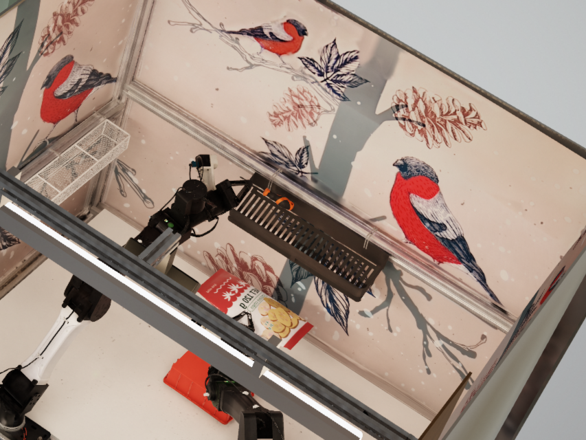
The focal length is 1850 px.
- What's the distance from my viewpoint to the black basket at x=376, y=259? Roughly is fine. Use a full sentence.
- Looking through the camera, the black basket at x=376, y=259 is about 450 centimeters away.
- What's the camera's distance to the white wire basket at x=40, y=177? Roughly is fine. Use a full sentence.
- The depth of the white wire basket at x=40, y=177 is 441 centimeters.
- i need the depth for the spot at x=120, y=284
Roughly is fine. Use a full sentence.
- In this image, the depth of the spot at x=120, y=284 is roughly 347 centimeters.
- The spot at x=271, y=133: less than 330 centimeters from camera?
- Nope.
- Give me the range from the camera to the spot at x=242, y=302. Roughly is fine. Tell me briefly.
- The camera depth at the spot at x=242, y=302 is 437 centimeters.
- Depth to the spot at x=72, y=388, please. Roughly is fine. Use a full sentence.
- From the lens, the spot at x=72, y=388 is about 447 centimeters away.
- What's the straight distance from the white wire basket at x=40, y=177 over to the spot at x=86, y=76? Roughly is fine. Use a full sentence.
- The distance from the white wire basket at x=40, y=177 to the spot at x=86, y=76 is 27 centimeters.
